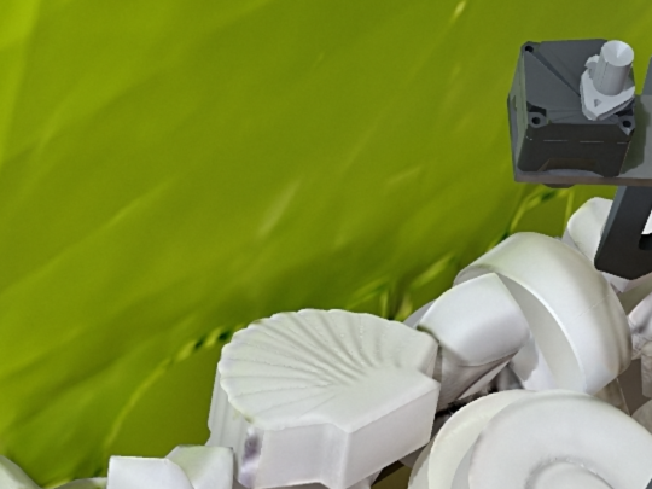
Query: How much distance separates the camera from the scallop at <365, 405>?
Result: 67.5 centimeters
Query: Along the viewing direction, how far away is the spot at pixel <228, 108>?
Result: 67.3 centimeters
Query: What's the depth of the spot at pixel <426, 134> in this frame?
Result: 77.2 centimeters
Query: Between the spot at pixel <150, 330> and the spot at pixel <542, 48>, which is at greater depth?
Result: the spot at pixel <150, 330>
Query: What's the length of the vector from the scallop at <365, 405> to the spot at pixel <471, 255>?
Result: 16.6 centimeters
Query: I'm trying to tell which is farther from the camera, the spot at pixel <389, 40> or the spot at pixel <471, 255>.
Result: the spot at pixel <471, 255>
